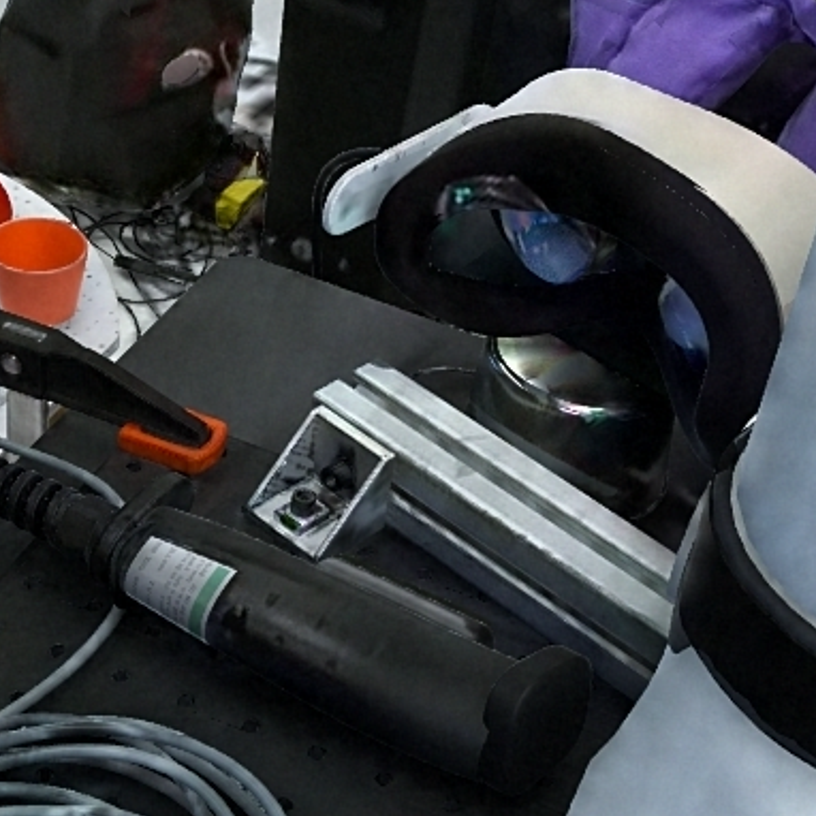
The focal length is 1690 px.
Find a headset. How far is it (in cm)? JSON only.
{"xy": [665, 227], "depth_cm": 60.2}
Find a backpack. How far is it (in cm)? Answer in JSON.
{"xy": [152, 101], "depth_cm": 195.1}
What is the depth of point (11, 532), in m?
0.66
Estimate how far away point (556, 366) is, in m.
0.69
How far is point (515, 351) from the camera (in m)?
0.69
